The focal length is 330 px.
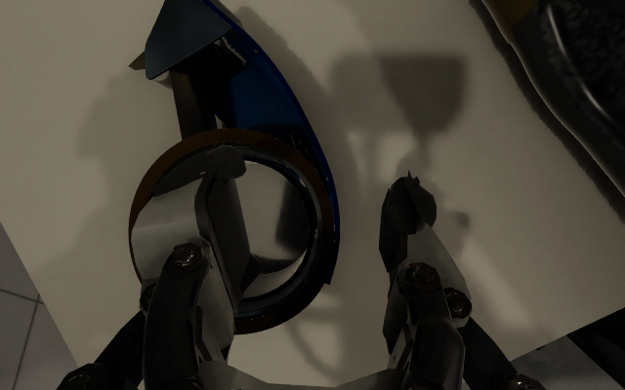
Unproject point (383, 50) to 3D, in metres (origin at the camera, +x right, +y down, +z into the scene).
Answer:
(0.042, -0.085, 0.193)

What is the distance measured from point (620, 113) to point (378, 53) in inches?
4.64

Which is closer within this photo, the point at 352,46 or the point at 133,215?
the point at 133,215

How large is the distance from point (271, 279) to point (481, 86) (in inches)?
6.50

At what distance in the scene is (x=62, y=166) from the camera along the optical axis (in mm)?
202

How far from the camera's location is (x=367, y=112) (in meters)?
0.195

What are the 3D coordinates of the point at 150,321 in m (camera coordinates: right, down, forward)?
(-0.033, 0.026, 0.067)

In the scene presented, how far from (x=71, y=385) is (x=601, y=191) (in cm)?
25.6

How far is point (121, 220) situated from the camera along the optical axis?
202 mm

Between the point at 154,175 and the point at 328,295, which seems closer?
the point at 154,175

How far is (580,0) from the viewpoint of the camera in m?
0.140

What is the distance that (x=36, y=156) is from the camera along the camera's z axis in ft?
0.664

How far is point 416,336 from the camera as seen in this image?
6.9cm

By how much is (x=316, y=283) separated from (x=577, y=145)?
17.4cm

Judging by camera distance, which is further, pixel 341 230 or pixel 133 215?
pixel 341 230

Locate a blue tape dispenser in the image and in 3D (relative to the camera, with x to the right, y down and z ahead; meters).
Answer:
(181, 58), at (-0.056, -0.058, 0.140)

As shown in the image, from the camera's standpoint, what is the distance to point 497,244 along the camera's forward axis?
196 millimetres

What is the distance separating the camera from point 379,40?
193 mm
